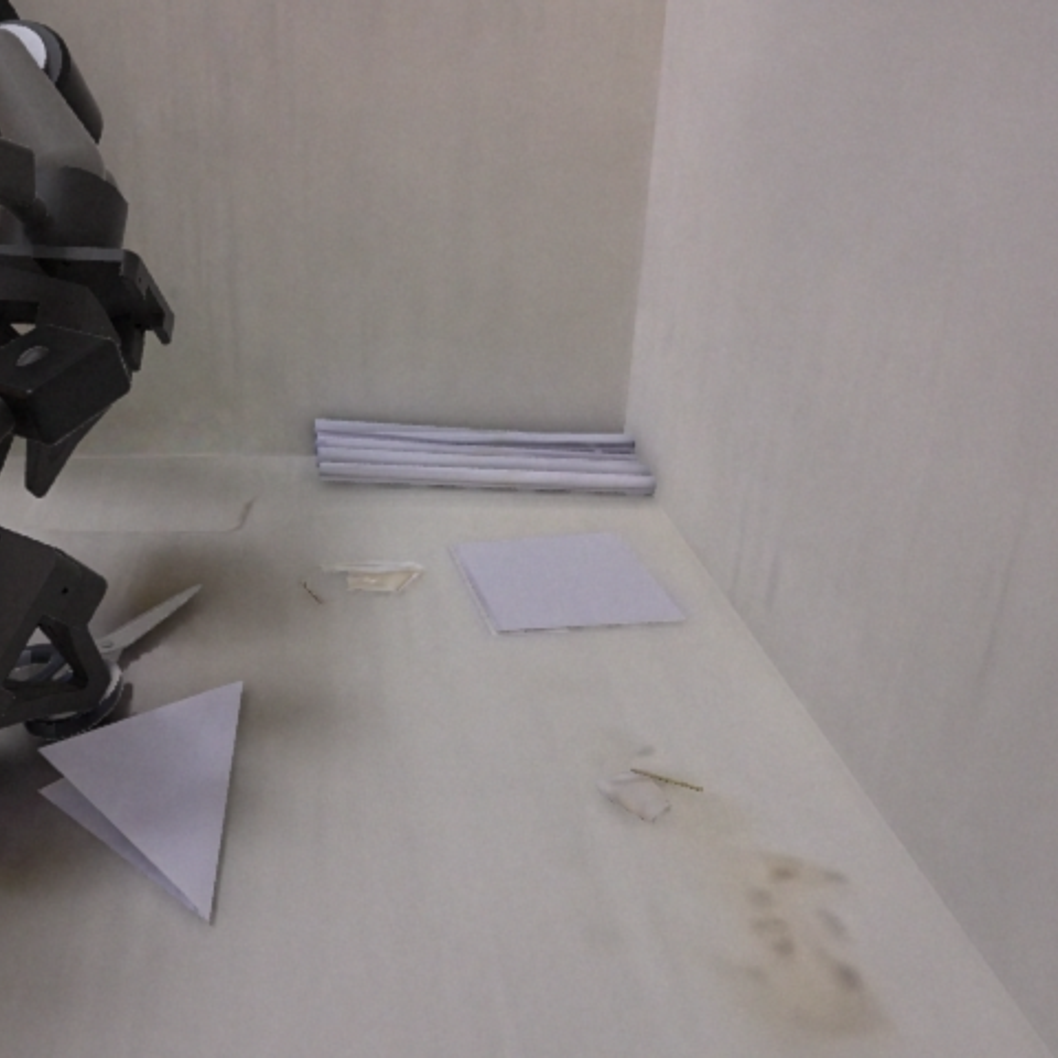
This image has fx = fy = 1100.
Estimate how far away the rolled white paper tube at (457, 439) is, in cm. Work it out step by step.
Physical size ≈ 19.4 cm
Endpoints: (337, 437), (634, 443)
Apparent size = √((634 − 337)² + (443 − 437)²) = 297 px
Depth = focal length × physical size / apparent size = 1100 × 19.4 / 297 = 71.9 cm
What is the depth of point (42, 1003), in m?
0.328
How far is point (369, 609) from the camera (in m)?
0.549
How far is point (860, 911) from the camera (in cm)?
36.9
